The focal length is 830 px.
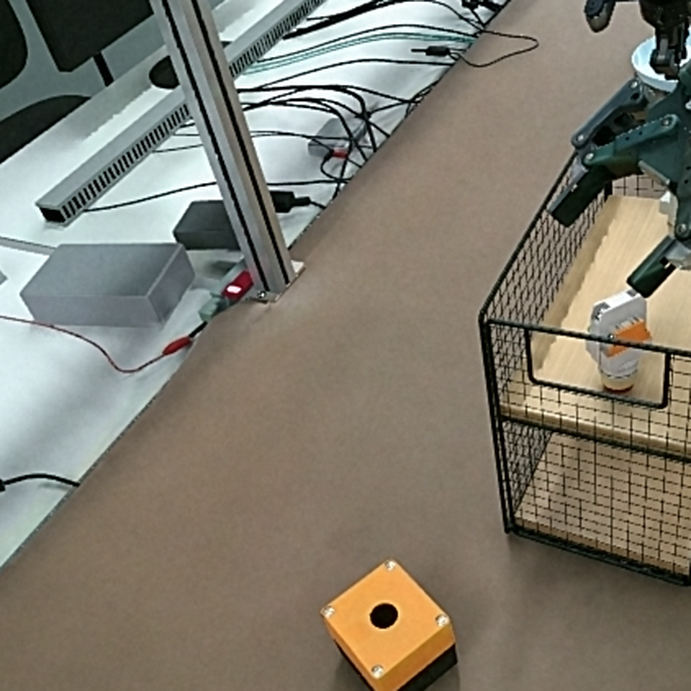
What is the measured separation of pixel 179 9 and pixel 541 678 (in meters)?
0.69

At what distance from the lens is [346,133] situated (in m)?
1.33

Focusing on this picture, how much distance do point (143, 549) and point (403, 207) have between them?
593mm

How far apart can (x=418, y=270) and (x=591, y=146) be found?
1.595 feet

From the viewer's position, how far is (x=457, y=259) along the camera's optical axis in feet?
3.44

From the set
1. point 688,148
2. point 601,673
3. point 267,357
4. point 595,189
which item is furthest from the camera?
point 267,357

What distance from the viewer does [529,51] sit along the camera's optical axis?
143.9 cm

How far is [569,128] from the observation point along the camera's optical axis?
1.22 metres

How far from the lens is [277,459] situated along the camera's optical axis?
86.0 centimetres

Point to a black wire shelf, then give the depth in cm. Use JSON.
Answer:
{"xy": [598, 500], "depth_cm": 71.3}

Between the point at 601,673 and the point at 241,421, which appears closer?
the point at 601,673

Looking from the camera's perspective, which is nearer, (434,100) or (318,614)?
(318,614)

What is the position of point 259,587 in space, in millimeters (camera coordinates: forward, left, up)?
(749, 77, -218)

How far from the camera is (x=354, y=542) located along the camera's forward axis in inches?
30.01

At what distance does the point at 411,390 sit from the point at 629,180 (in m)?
0.45

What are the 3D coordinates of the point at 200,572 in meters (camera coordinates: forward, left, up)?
(0.775, 0.134, -0.211)

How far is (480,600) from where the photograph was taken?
0.69 meters

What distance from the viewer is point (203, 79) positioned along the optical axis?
87.8 cm
